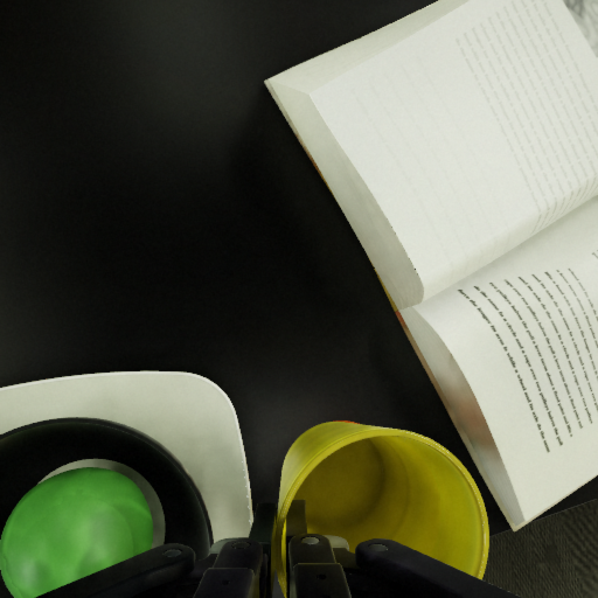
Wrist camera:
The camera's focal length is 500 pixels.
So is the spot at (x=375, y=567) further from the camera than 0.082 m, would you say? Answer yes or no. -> Yes.
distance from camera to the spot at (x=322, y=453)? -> 0.173 m.
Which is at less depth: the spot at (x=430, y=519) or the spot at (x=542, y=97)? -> The spot at (x=430, y=519).
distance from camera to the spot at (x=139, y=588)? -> 0.123 m.
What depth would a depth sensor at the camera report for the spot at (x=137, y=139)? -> 0.355 m.
